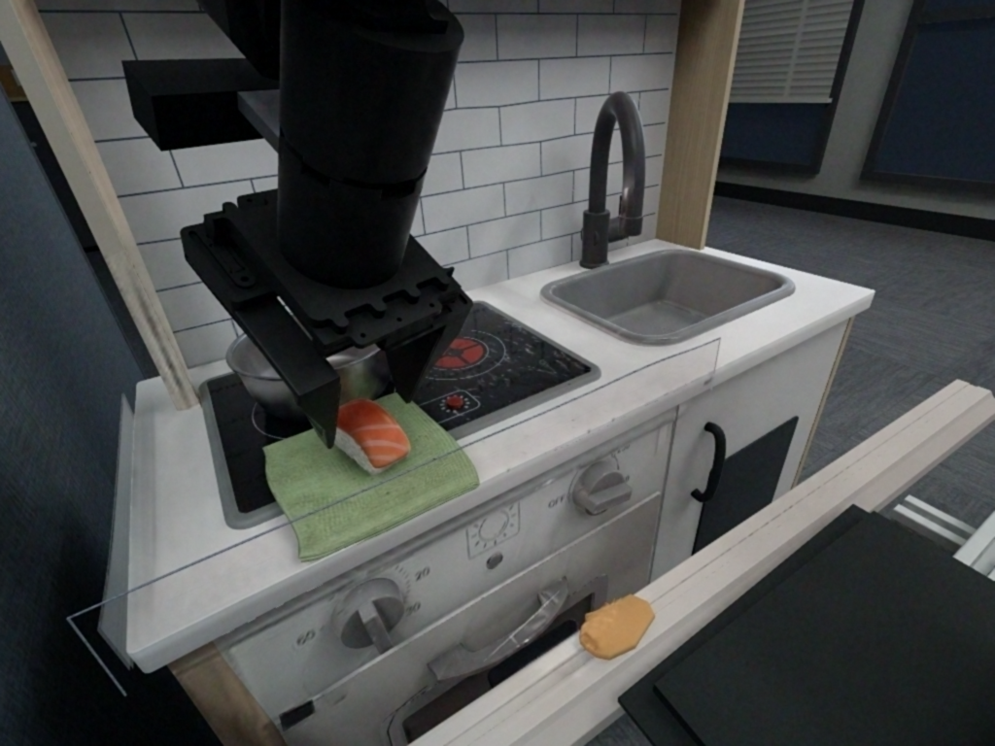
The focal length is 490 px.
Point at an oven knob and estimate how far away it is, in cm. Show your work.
Position in the image: (375, 610)
Edge pixels: (356, 648), (379, 578)
Size in pixels = √((379 − 356)² + (648 − 578)²) = 74 px
Real size ≈ 4.2 cm
Distance from the camera = focal length × real size / size in pixels = 490 × 4.2 / 74 = 27.8 cm
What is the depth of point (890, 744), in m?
0.164
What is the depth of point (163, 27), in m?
0.342
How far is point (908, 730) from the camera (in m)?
0.167
